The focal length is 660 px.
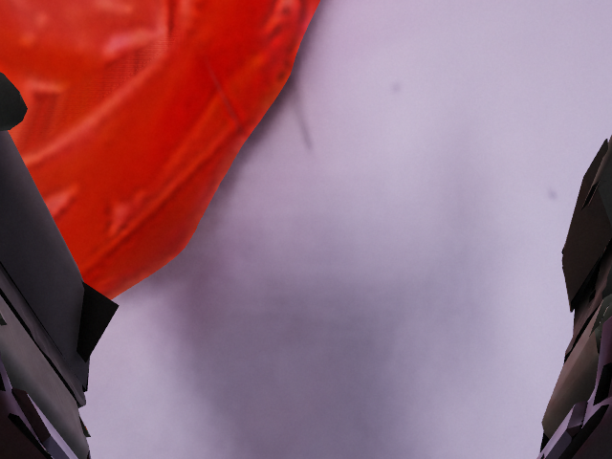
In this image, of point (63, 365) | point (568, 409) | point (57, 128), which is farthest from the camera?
point (57, 128)

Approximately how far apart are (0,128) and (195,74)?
0.13 metres

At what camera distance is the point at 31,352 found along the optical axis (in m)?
0.09

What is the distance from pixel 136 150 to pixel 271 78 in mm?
48

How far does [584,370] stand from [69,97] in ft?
0.60

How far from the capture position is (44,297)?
0.11 metres

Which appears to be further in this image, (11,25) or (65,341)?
(11,25)

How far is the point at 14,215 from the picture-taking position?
3.94 inches

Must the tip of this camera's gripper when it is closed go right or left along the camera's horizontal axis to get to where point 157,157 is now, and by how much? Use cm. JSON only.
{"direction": "left", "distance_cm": 4.8}

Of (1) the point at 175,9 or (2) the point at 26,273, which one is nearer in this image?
(2) the point at 26,273

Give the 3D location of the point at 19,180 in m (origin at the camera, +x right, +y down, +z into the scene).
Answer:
(-0.045, -0.008, 0.104)

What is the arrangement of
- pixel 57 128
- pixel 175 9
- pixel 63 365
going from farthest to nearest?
pixel 175 9
pixel 57 128
pixel 63 365

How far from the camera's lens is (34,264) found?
106mm

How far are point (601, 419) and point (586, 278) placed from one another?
0.138ft

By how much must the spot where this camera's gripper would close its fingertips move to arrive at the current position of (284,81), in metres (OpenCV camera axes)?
(-0.009, -0.027, 0.082)

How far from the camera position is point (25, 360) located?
0.290ft

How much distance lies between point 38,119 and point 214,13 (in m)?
0.07

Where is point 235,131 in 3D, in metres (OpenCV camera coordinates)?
(-0.023, -0.032, 0.216)

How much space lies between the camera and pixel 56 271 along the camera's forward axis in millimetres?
116

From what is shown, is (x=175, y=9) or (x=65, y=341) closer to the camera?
(x=65, y=341)

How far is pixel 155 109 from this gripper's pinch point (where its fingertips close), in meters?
0.09

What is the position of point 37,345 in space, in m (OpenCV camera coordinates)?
(-0.041, 0.018, 0.100)

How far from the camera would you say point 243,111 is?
8.44 inches

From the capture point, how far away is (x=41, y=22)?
231 millimetres

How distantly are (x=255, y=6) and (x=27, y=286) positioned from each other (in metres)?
0.13

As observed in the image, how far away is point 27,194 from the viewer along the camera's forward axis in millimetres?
106

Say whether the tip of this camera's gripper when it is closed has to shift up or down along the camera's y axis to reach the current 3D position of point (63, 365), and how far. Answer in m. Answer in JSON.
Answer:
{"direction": "down", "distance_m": 0.045}
